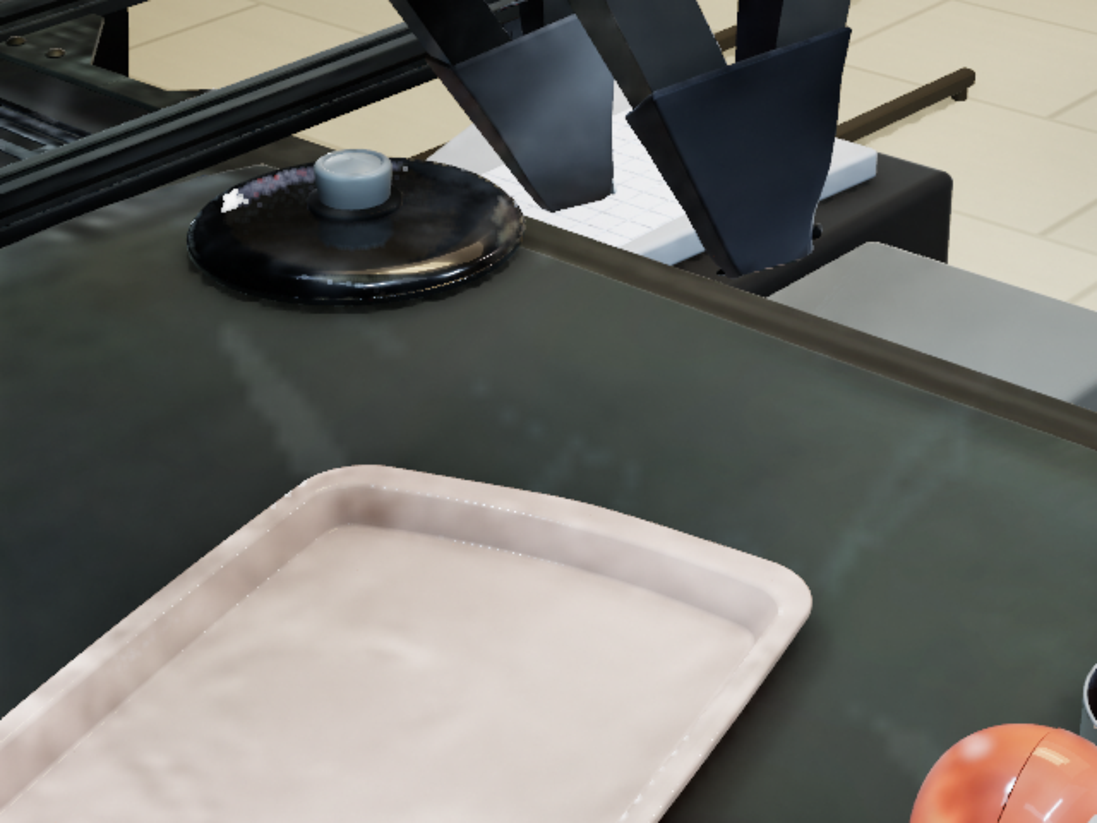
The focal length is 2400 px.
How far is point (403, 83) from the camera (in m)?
0.951
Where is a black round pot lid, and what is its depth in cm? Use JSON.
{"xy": [280, 222], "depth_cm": 80.7}
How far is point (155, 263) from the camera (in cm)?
81.1
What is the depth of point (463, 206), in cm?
81.7
